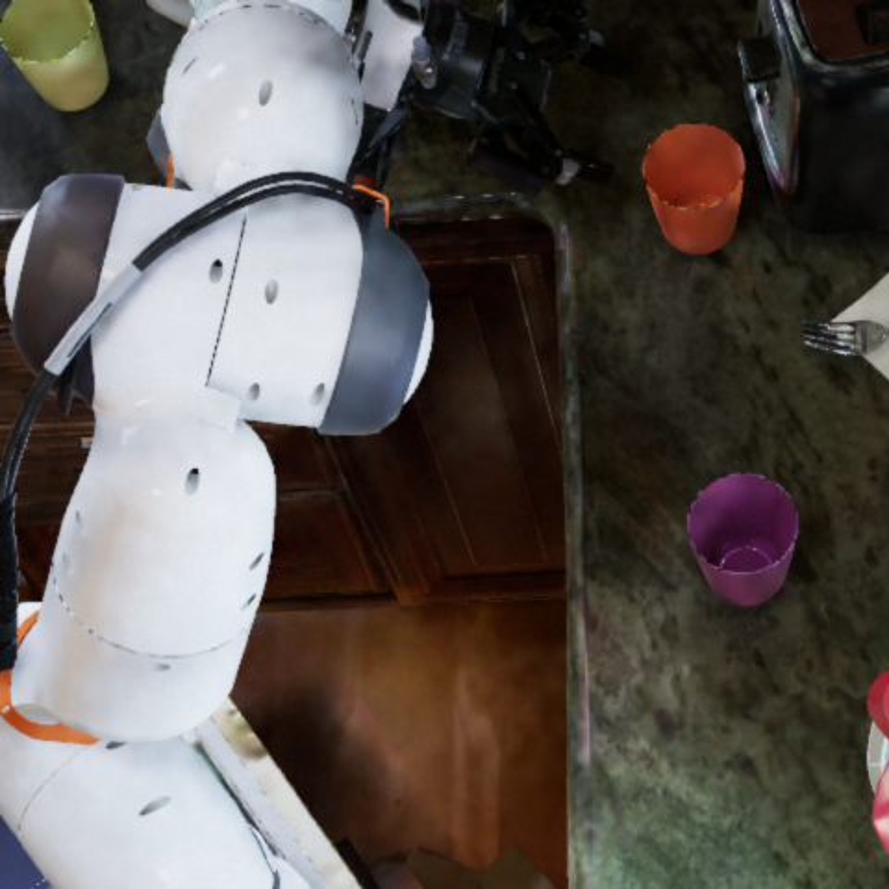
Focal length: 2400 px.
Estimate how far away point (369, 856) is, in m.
2.606
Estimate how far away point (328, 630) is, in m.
2.730
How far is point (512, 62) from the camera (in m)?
1.702
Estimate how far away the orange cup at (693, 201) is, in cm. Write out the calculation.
Real size ≈ 10.0 cm
Endpoints: (693, 122), (693, 253)
Apparent size = 253 − 122 = 131 px
Distance from the camera = focal length × real size ÷ apparent size = 2400 × 10.0 ÷ 131 = 183.2 cm
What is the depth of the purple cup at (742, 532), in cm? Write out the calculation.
Real size ≈ 9.5 cm
Endpoints: (742, 474), (742, 605)
Apparent size = 605 − 474 = 131 px
Distance from the camera = focal length × real size ÷ apparent size = 2400 × 9.5 ÷ 131 = 174.0 cm
